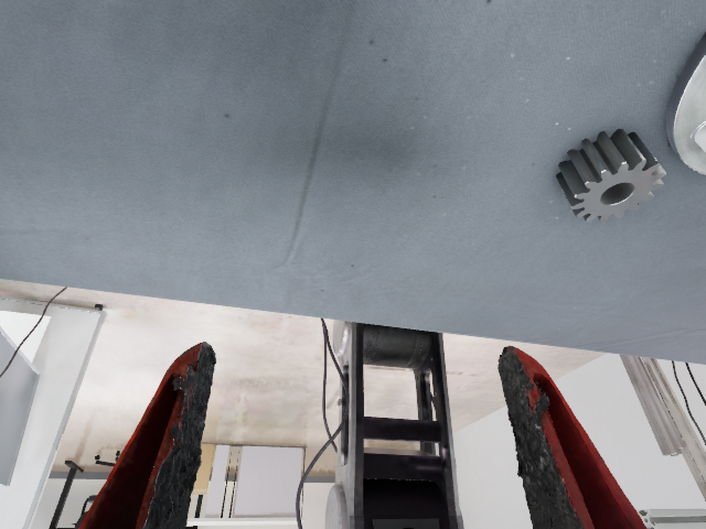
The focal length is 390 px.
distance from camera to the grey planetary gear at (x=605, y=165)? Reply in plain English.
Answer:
Relative to the camera, the grey planetary gear at (x=605, y=165) sits at a depth of 19.0 cm.
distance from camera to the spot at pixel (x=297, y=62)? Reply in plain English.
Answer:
Relative to the camera, the spot at pixel (x=297, y=62) sits at a depth of 16.7 cm.
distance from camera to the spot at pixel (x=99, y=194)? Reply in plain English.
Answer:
Relative to the camera, the spot at pixel (x=99, y=194) sits at a depth of 22.3 cm.
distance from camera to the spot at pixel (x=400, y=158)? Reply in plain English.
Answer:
Relative to the camera, the spot at pixel (x=400, y=158) sits at a depth of 20.9 cm.
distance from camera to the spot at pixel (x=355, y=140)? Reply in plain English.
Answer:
Relative to the camera, the spot at pixel (x=355, y=140) sits at a depth of 19.9 cm.
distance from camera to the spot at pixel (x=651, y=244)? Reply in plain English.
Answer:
Relative to the camera, the spot at pixel (x=651, y=244) sits at a depth of 27.4 cm.
